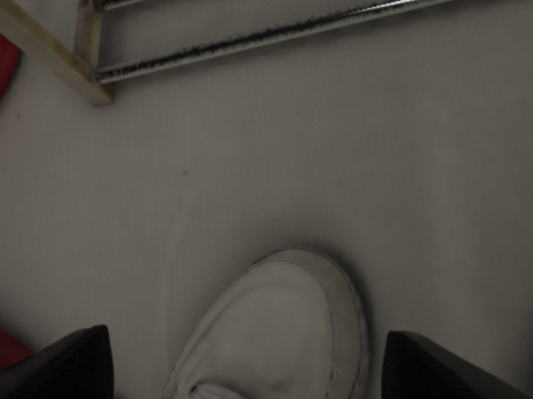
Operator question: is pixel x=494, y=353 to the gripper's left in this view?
No.
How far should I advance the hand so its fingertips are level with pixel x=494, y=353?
13.8 centimetres.
